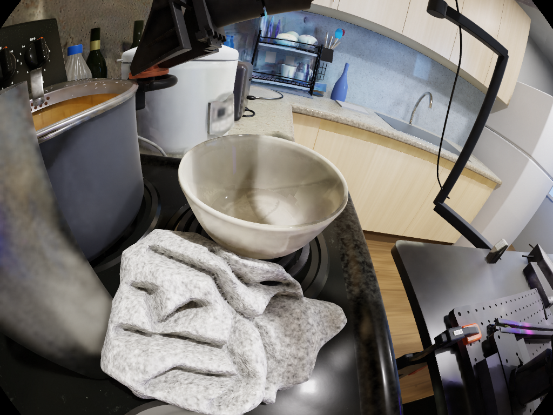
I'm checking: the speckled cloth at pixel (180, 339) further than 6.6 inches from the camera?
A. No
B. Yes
A. No
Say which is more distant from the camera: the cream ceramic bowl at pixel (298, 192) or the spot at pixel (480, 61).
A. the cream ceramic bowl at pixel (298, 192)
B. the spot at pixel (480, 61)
B. the spot at pixel (480, 61)
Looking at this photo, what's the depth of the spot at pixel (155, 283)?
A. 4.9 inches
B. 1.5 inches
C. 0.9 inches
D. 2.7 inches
A. 4.9 inches
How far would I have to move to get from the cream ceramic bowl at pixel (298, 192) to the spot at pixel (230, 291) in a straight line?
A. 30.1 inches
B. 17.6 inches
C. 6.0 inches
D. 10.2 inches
C. 6.0 inches
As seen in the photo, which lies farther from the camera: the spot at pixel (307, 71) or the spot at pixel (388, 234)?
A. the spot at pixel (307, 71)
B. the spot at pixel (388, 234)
B. the spot at pixel (388, 234)
